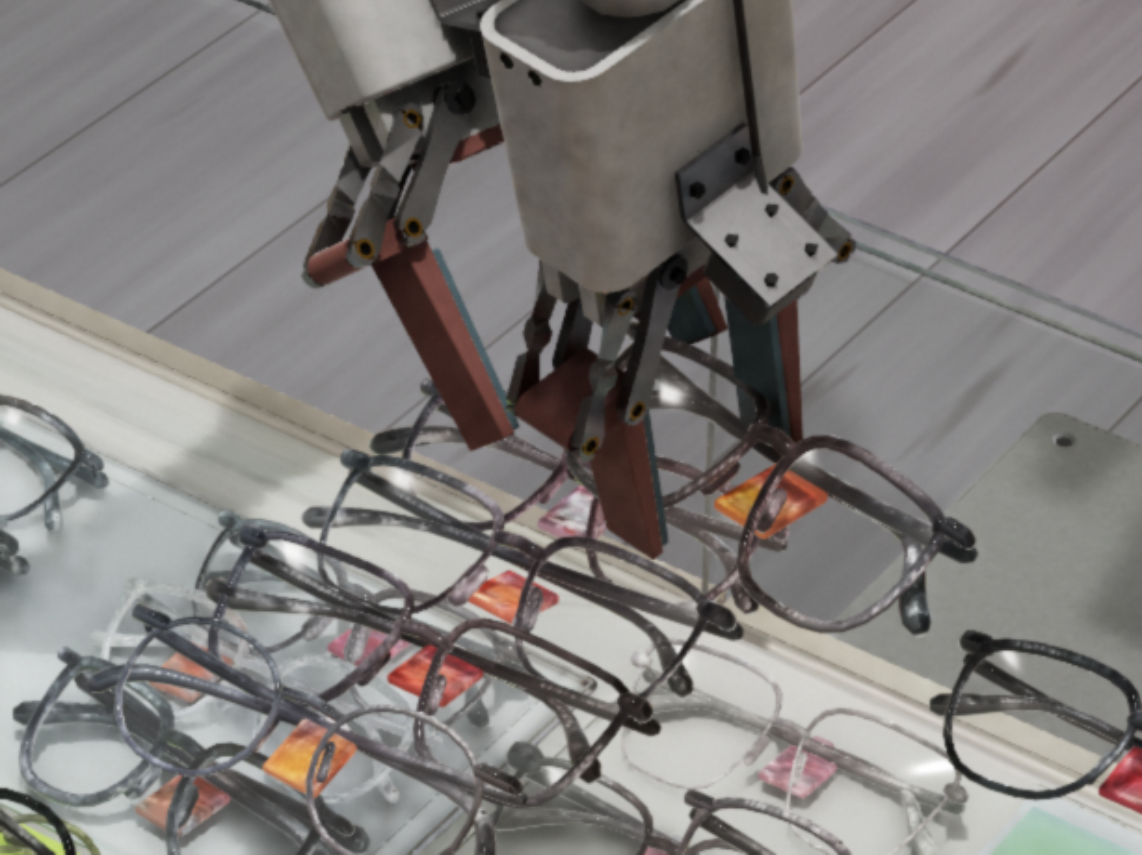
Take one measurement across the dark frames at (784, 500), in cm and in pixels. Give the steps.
Physical size ~ 5.0 cm
Edges: (738, 570), (829, 435)
Size in the image = sqrt((829 - 738)**2 + (570 - 435)**2) = 163 px
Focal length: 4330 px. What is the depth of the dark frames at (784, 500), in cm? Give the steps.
Depth = focal length * physical size / size in the image = 4330 * 5.0 / 163 = 132.8 cm
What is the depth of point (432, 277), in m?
1.29
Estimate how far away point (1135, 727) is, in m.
1.32
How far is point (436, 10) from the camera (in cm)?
129.4
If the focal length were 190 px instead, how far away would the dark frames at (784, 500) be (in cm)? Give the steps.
Depth = focal length * physical size / size in the image = 190 * 5.0 / 163 = 5.8 cm
